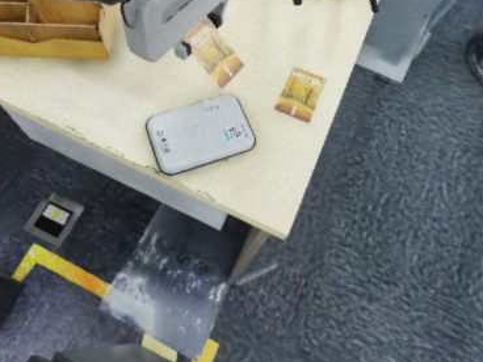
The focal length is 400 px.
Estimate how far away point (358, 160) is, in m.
1.332
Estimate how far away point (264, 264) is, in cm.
117.6
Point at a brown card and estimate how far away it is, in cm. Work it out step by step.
Location: (292, 96)
Opposite edges: (283, 87), (318, 101)
Size in pixels = sqrt((318 - 283)**2 + (101 - 87)**2) = 38 px
Actual size ~ 5.4 cm
Distance from the camera = focal length * actual size / size in pixels = 400 * 5.4 / 38 = 56.8 cm
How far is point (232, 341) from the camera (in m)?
1.083
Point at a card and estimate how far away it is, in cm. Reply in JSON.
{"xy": [218, 70], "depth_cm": 52.8}
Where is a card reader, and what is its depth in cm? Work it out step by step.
Location: (184, 144)
Opposite edges: (152, 149), (246, 118)
Size in pixels = sqrt((246 - 152)**2 + (149 - 118)**2) = 99 px
Actual size ~ 13.1 cm
Distance from the camera = focal length * actual size / size in pixels = 400 * 13.1 / 99 = 52.9 cm
